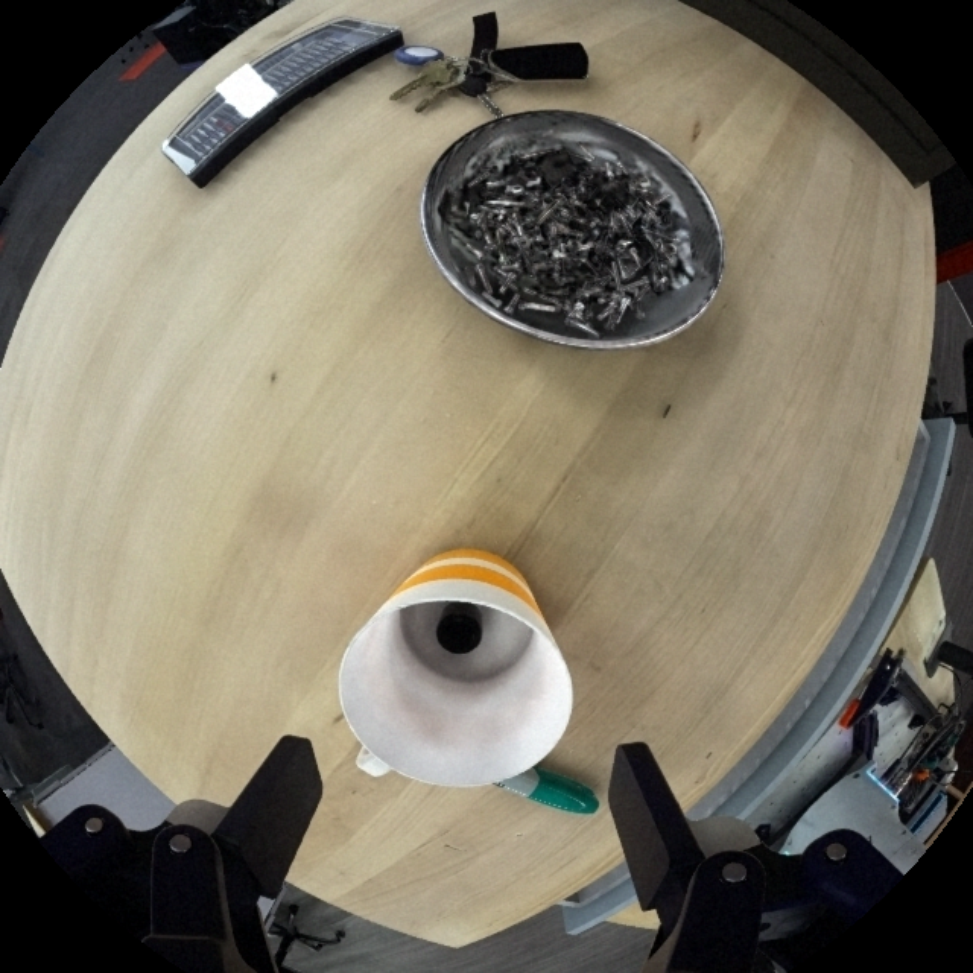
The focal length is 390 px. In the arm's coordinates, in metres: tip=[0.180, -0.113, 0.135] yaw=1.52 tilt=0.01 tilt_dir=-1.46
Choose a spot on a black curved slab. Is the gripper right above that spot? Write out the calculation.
Black curved slab: at (213, 139)
Spot straight below the gripper: (474, 641)
Error right in the image ≈ -0.193 m
Error up in the image ≈ 0.318 m
Image right, in the arm's axes = (cos(yaw), sin(yaw)) = (cos(1.52), sin(1.52)) = (0.051, 0.999)
Image up, in the arm's axes = (-sin(yaw), cos(yaw)) = (-0.999, 0.051)
Move = error right × image right + error up × image up = -0.193 × (0.051, 0.999) + 0.318 × (-0.999, 0.051) = (-0.328, -0.177) m
New position = tip + move = (0.180, -0.113) + (-0.328, -0.177) = (-0.148, -0.290) m
Length of the move = √((-0.328)² + (-0.177)²) = 0.373 m
Lined up (within 0.02 m)? 0.373 ≥ 0.02, so no
